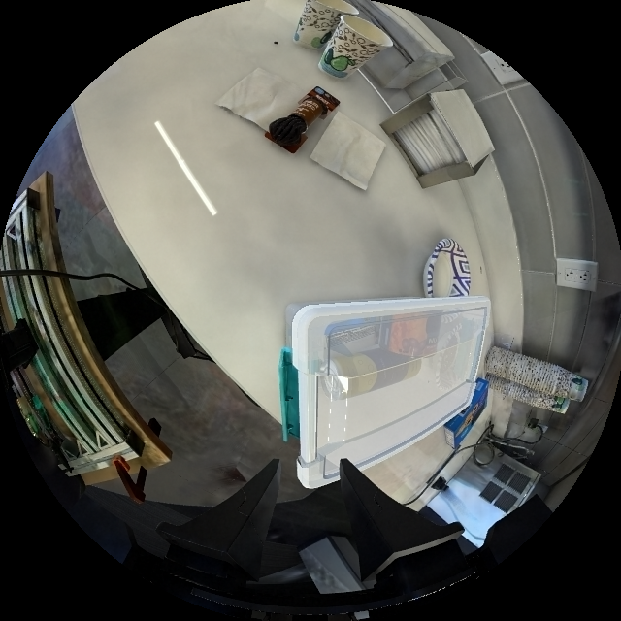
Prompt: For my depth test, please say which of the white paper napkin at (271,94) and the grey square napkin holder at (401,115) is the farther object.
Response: grey square napkin holder

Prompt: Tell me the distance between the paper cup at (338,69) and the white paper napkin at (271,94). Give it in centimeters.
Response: 13.3

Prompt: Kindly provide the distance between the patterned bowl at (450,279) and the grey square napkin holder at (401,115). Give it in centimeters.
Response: 31.6

